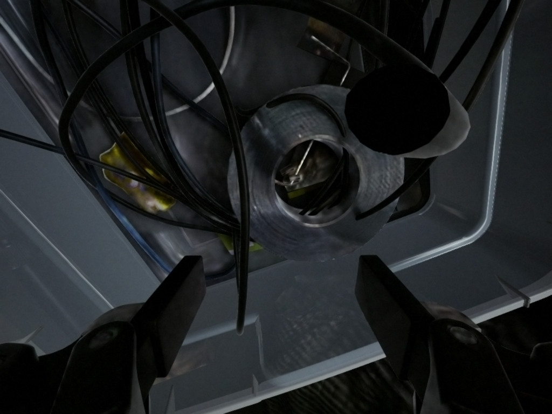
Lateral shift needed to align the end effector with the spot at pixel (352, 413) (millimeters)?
right by 75
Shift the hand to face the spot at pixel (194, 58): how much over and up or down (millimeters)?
left by 75 and up by 129
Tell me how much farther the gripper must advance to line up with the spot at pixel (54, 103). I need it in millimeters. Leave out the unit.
120
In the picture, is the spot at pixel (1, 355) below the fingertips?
yes
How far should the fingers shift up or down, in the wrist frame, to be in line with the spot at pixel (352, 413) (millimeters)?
down by 204
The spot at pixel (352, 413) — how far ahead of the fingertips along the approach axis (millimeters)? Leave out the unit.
58
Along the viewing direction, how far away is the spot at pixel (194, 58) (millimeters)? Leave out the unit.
194
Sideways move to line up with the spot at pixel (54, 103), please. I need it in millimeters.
left by 199
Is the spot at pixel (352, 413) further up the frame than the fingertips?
no
